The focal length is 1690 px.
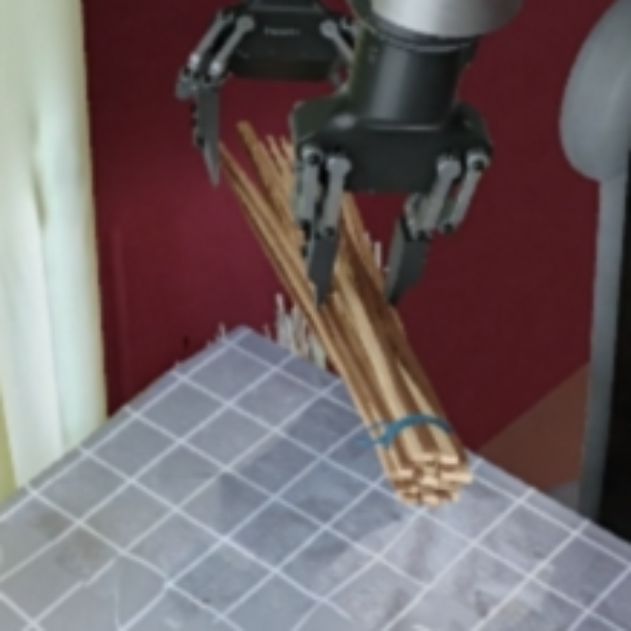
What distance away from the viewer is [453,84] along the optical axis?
75.4cm

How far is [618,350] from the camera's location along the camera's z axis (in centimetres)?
130.3

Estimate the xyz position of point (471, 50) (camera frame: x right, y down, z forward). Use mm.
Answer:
(67, -114, 743)

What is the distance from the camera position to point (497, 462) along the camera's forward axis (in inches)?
87.29

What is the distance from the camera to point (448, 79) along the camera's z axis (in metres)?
0.75

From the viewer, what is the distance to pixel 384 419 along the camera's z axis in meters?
0.73

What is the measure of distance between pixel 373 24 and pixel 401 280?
0.16 m

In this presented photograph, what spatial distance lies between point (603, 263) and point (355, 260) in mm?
417

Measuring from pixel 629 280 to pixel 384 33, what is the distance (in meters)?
0.57

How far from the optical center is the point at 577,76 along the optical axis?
3.843 ft

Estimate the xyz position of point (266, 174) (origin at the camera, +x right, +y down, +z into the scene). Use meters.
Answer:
(-0.030, -0.085, 1.026)

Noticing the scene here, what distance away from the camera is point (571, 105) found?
46.35 inches

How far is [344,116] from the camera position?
76.8cm

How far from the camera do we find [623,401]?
1.34 m

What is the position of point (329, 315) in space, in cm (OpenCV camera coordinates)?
(0.7, 0.0, 83.5)
